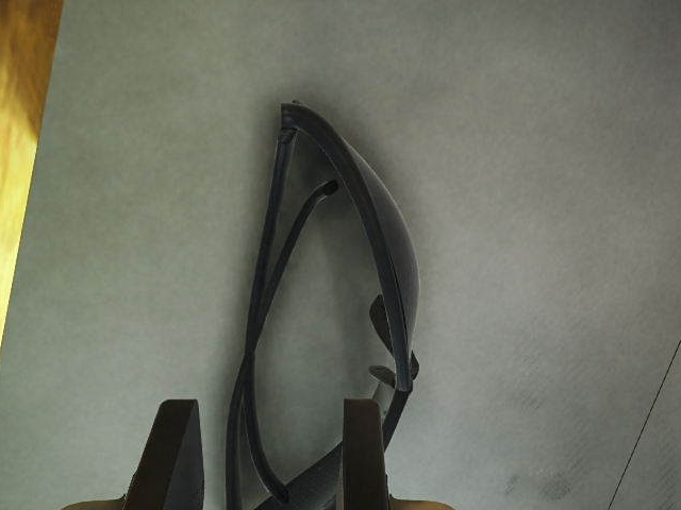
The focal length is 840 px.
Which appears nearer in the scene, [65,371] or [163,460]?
[163,460]

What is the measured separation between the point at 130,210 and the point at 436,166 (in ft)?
0.292

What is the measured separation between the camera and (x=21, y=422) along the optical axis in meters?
0.242

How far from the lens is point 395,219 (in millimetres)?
222

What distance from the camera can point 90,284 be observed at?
0.233 meters

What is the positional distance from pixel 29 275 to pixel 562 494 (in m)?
0.203

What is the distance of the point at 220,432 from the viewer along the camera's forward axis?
0.261 meters

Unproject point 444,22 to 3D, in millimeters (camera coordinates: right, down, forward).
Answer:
(29, -65, 234)

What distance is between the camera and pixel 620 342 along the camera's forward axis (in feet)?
0.959

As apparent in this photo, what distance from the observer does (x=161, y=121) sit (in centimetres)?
22.3

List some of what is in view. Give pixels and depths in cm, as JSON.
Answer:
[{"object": "black folded wraparound sunglasses", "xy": [322, 489], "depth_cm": 26.2}]

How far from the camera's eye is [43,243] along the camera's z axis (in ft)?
0.739

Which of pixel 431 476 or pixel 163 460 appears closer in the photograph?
pixel 163 460

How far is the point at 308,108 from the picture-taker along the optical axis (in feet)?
0.718

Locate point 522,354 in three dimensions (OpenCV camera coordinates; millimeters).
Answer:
(61, 33, 282)

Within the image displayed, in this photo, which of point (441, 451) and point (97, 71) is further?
point (441, 451)

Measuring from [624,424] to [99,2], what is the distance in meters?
0.227

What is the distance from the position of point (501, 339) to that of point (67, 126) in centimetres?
15.1
